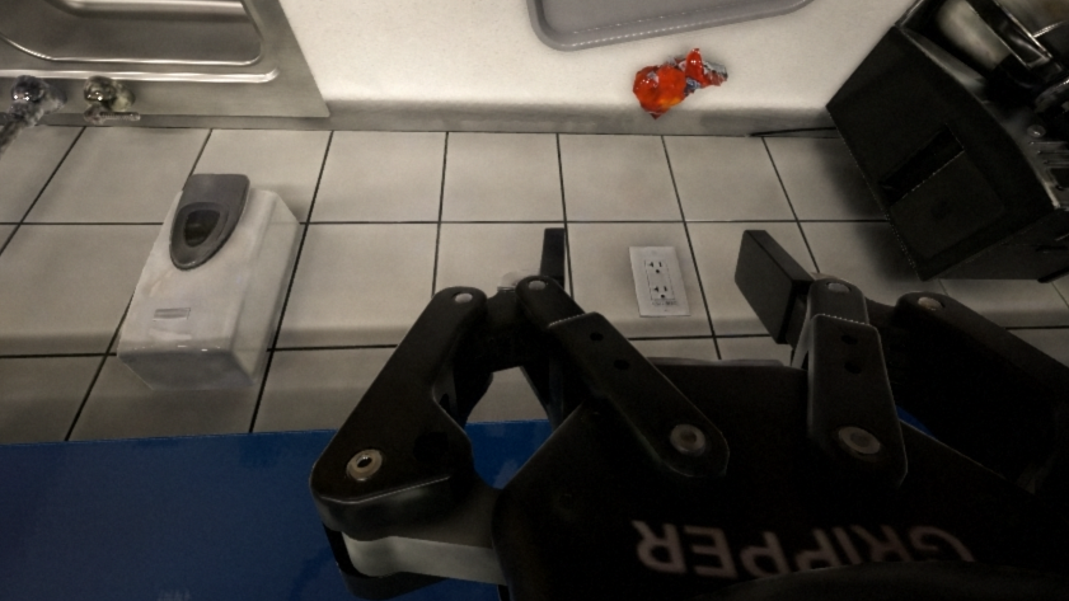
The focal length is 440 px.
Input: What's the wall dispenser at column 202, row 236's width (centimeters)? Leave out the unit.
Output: 8.0
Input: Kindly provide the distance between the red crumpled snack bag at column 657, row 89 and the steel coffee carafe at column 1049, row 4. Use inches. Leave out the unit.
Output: 18.5
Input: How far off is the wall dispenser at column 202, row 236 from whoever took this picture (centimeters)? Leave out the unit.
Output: 54.4
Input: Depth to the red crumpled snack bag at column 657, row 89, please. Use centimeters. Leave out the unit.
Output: 72.3
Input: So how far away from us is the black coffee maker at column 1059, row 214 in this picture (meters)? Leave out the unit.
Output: 0.491
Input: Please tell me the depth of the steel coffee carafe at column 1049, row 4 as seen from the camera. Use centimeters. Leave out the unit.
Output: 53.9
